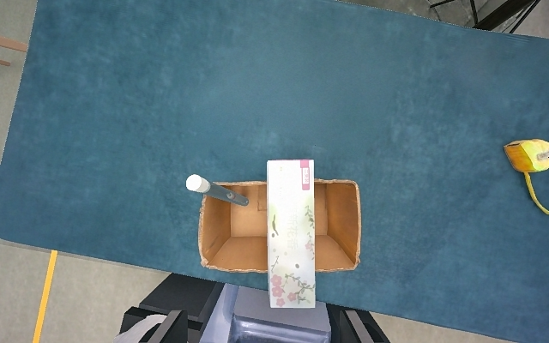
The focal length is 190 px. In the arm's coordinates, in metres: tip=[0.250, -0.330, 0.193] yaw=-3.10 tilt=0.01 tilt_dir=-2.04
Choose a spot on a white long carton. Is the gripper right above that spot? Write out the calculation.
White long carton: at (283, 209)
Spot straight below the gripper: (269, 237)
Offset right in the image ≈ 0.017 m
Offset up in the image ≈ 0.035 m
Image right, in the arm's axes = (cos(yaw), sin(yaw)) = (cos(-3.10), sin(-3.10)) = (-0.999, -0.042)
Image up, in the arm's axes = (-sin(yaw), cos(yaw)) = (0.042, -0.999)
Move = offset right × image right + offset up × image up = 0.017 × (-0.999, -0.042) + 0.035 × (0.042, -0.999) = (-0.016, -0.036) m
New position = tip + move = (0.250, -0.330) + (-0.016, -0.036) = (0.234, -0.366) m
Distance to move = √((-0.016)² + (-0.036)²) = 0.039 m
Lined up (within 0.02 m)? 0.039 ≥ 0.02, so no
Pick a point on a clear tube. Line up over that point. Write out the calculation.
Clear tube: at (226, 193)
Spot straight below the gripper: (269, 237)
Offset right in the image ≈ -0.070 m
Offset up in the image ≈ 0.050 m
Image right, in the arm's axes = (cos(yaw), sin(yaw)) = (cos(-3.10), sin(-3.10)) = (-0.999, -0.042)
Image up, in the arm's axes = (-sin(yaw), cos(yaw)) = (0.042, -0.999)
Move = offset right × image right + offset up × image up = -0.070 × (-0.999, -0.042) + 0.050 × (0.042, -0.999) = (0.072, -0.047) m
New position = tip + move = (0.250, -0.330) + (0.072, -0.047) = (0.322, -0.377) m
Distance to move = √(0.072² + (-0.047)²) = 0.086 m
Lined up before the move (within 0.02 m)? 0.086 ≥ 0.02, so no
